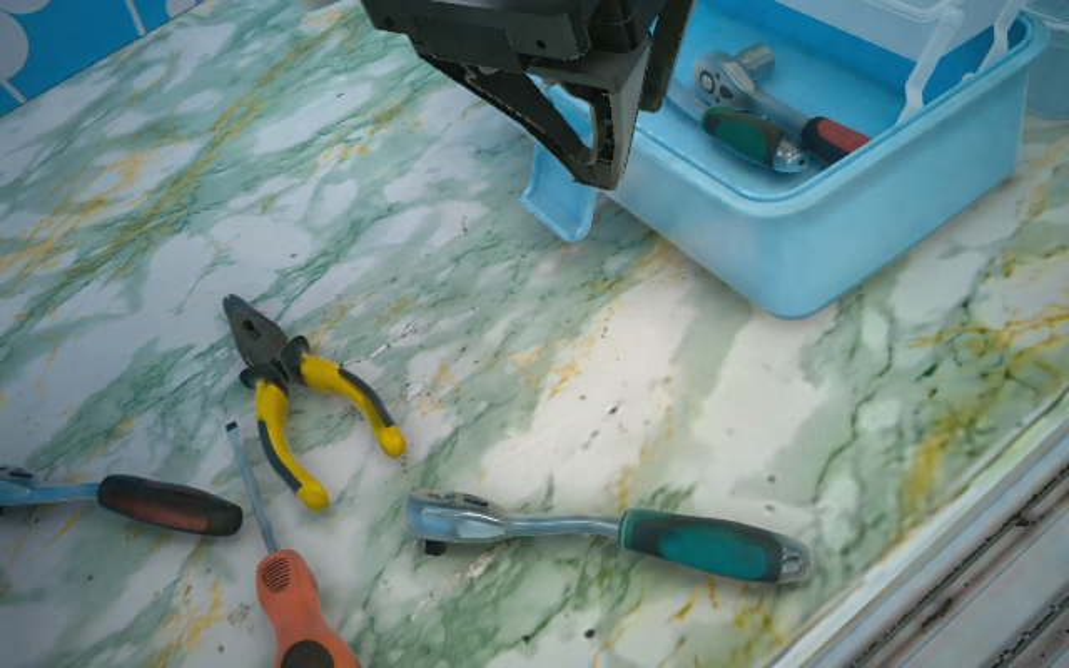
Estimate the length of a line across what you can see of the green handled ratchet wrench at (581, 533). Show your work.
Physical size ≈ 14.9 cm
Edges: (402, 519), (809, 553)
Apparent size = √((809 − 402)² + (553 − 519)²) = 408 px
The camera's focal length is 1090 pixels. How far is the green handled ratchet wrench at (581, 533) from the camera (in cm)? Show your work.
Distance from the camera = focal length × physical size ÷ apparent size = 1090 × 14.9 ÷ 408 = 39.8 cm
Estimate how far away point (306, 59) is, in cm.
74.0
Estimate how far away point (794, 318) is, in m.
0.453
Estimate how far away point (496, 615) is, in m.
0.398
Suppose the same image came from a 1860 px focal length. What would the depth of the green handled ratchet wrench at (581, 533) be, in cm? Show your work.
Distance from the camera = focal length × physical size ÷ apparent size = 1860 × 14.9 ÷ 408 = 67.9 cm
